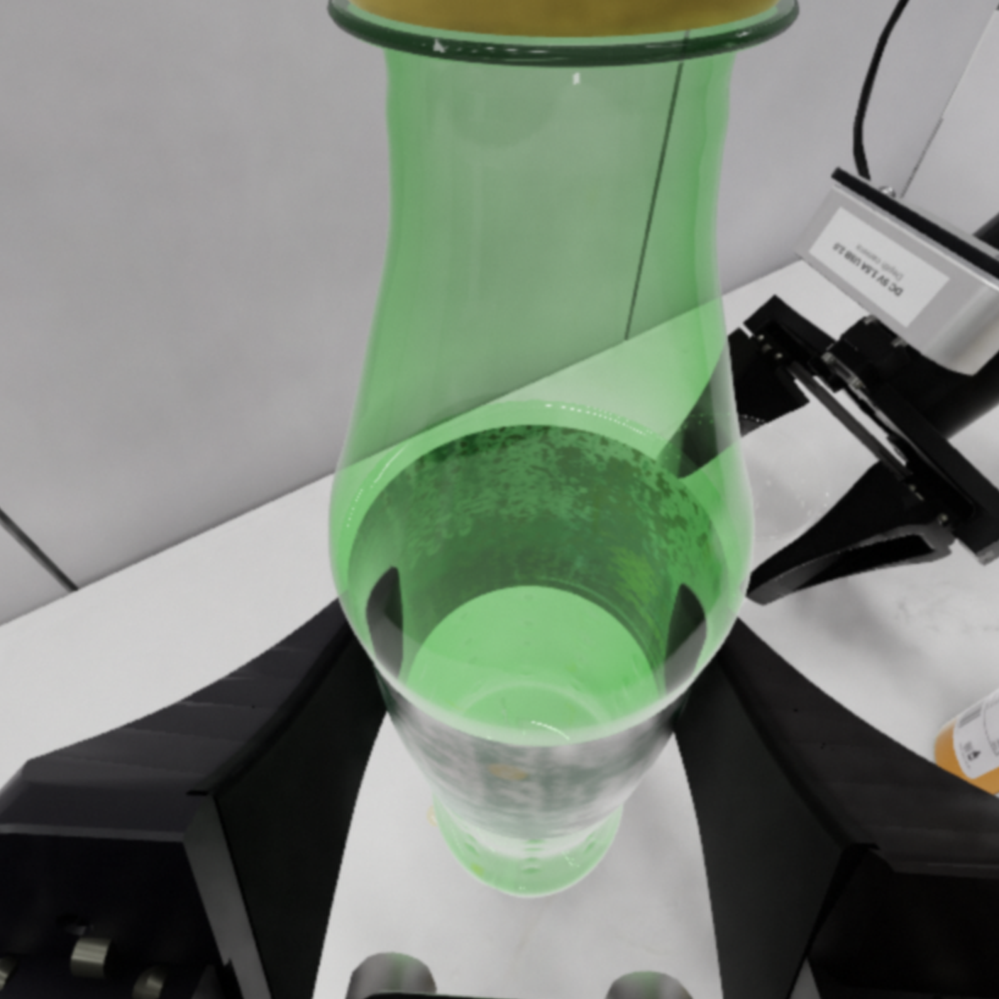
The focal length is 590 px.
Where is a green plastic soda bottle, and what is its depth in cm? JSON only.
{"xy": [552, 270], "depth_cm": 4.4}
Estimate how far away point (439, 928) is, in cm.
22.5
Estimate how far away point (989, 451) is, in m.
0.399
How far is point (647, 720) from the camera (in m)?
0.080
